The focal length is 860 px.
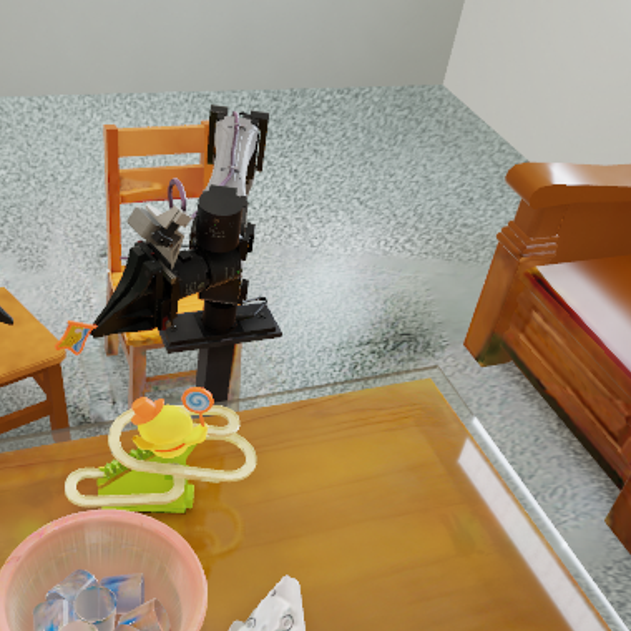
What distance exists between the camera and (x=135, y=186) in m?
2.014

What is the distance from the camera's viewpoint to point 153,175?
2019 millimetres

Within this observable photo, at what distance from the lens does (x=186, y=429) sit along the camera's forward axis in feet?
3.804

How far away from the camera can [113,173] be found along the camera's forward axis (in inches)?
77.74

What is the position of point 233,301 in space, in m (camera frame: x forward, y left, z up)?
(1.540, 0.148, 0.025)

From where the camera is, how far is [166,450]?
1175mm

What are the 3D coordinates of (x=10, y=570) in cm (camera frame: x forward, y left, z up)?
(105.6, 37.8, -31.5)

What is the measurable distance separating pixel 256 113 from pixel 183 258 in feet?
1.118

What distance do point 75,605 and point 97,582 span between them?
64 mm

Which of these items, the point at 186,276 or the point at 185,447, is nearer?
the point at 186,276

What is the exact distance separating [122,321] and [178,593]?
0.366 metres

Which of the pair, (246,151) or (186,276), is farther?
(246,151)

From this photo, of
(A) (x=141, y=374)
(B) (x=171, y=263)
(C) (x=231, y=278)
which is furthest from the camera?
(A) (x=141, y=374)

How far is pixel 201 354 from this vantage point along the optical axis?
5.530ft

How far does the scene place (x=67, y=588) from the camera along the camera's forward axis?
1097mm

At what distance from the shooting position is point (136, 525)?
1147 mm

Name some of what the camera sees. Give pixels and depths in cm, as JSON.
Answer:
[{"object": "toy slide track", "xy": [148, 472], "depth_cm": 123.7}, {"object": "translucent cup", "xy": [153, 610], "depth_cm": 107.7}]

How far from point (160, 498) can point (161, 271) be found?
14.15 inches
